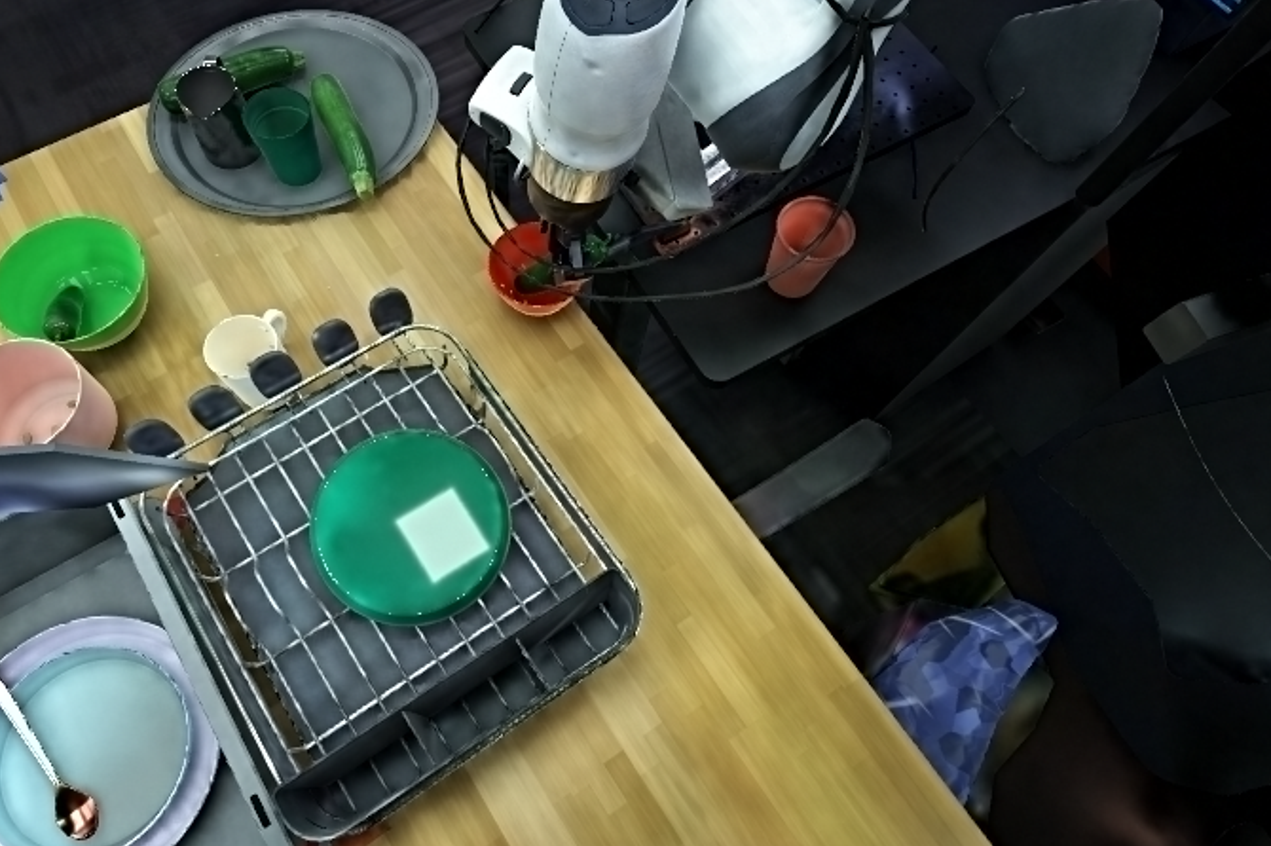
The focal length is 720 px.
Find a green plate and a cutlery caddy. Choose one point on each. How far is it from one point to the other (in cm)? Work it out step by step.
Green plate: at (408, 509), depth ≈ 65.0 cm
Cutlery caddy: at (442, 704), depth ≈ 61.6 cm
Gap in the image plane ≈ 17.0 cm
Depth gap = 65.0 − 61.6 = 3.4 cm
Total distance = √(gap in the image plane² + depth gap²) = √(17.0² + 3.4²) = 17.3 cm
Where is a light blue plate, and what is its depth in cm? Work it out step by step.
Location: (124, 725)
Edges: (12, 688), (150, 826)
Size in the image = √((150 − 12)² + (826 − 688)²) = 195 px
Physical size ≈ 18.0 cm
Depth = focal length × physical size / size in the image = 720 × 18.0 / 195 = 66.5 cm
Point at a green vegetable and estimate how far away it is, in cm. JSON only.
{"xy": [336, 118], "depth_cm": 85.7}
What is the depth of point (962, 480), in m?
1.54
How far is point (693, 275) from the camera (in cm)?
80.3
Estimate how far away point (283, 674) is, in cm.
66.3
